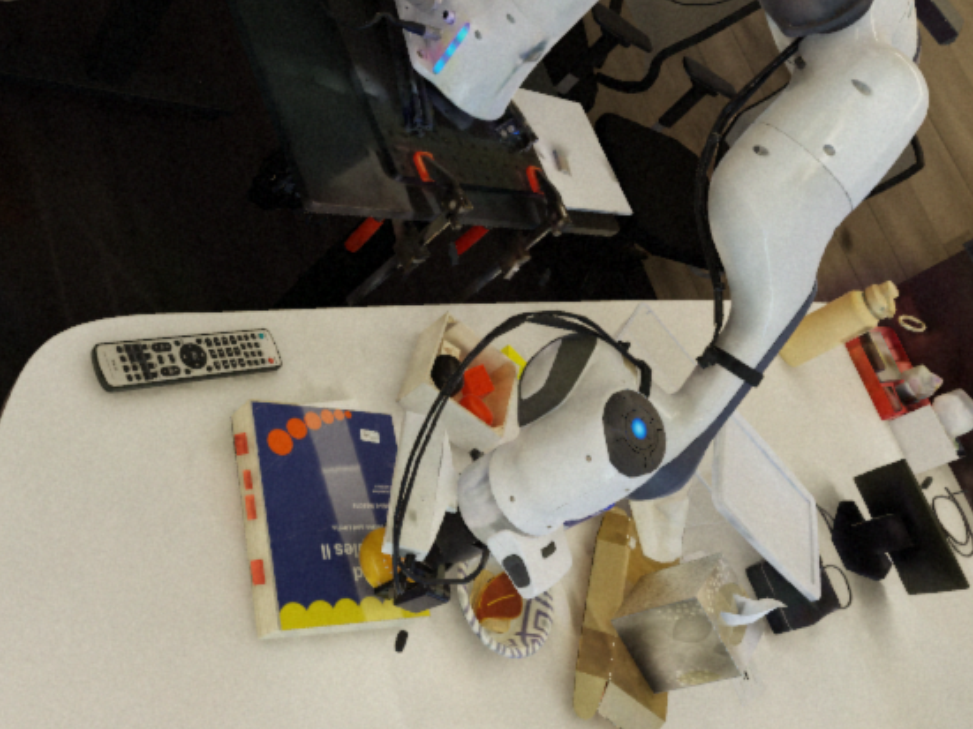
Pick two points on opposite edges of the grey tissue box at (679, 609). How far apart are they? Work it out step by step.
Real span ≈ 16.1 cm
Endpoints: (656, 570), (720, 679)
Span in pixels = sqrt((720 - 656)^2 + (679 - 570)^2) = 126 px
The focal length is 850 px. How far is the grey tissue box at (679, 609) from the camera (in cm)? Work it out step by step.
Depth = focal length * real span / span in pixels = 850 * 16.1 / 126 = 108.6 cm
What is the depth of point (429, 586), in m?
0.778
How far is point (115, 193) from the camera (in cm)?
185.0
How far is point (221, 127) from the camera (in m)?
2.136
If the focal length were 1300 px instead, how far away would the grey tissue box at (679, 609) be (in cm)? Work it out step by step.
Depth = focal length * real span / span in pixels = 1300 * 16.1 / 126 = 166.1 cm
